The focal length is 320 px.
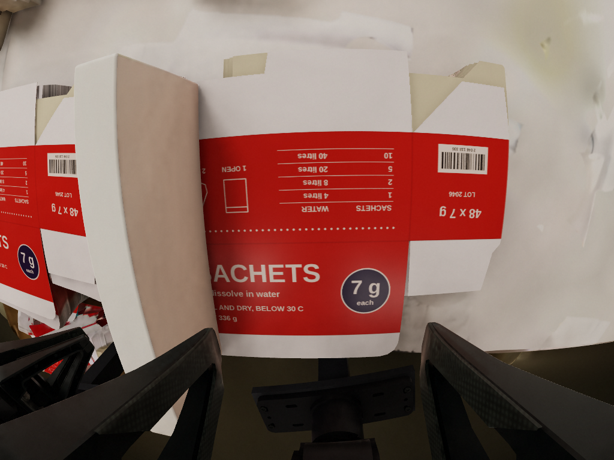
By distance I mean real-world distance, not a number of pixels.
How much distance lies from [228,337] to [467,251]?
0.749 feet

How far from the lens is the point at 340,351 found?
277mm

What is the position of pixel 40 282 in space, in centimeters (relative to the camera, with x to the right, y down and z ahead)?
(-30.1, 5.9, 26.4)

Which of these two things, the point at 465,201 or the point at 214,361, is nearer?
the point at 214,361

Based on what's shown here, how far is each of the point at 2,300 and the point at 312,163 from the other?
1.484 feet

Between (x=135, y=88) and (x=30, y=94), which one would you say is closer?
(x=135, y=88)

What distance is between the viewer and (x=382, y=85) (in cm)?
21.3

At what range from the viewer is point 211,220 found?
247 millimetres

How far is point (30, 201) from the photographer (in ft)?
0.783

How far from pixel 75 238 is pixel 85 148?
17.3 centimetres

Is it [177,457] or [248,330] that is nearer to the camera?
[177,457]

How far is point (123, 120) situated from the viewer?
12.8cm

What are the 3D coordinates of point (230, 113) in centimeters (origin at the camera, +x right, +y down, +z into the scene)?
(-5.8, -8.8, 22.3)

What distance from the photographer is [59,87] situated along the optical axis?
235 millimetres

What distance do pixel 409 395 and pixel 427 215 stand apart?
25.0 centimetres

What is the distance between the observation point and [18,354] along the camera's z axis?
0.153m

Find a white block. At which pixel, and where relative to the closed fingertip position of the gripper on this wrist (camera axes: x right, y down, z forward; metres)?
[151, 169], offset (-0.091, -0.071, 0.064)

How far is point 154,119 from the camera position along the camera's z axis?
0.519 ft
